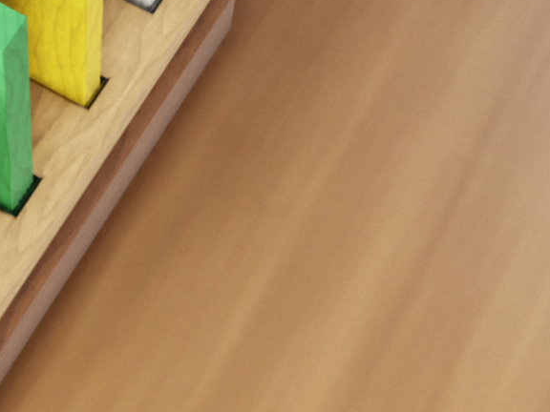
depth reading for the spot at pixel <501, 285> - 497 millimeters
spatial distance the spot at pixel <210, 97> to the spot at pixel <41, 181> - 75 millimeters
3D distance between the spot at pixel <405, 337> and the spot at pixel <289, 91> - 79 millimeters
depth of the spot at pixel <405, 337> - 488 millimeters
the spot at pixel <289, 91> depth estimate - 515 millimeters
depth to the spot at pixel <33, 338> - 477 millimeters
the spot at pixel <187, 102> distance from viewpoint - 510 millimeters
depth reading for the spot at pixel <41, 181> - 453 millimeters
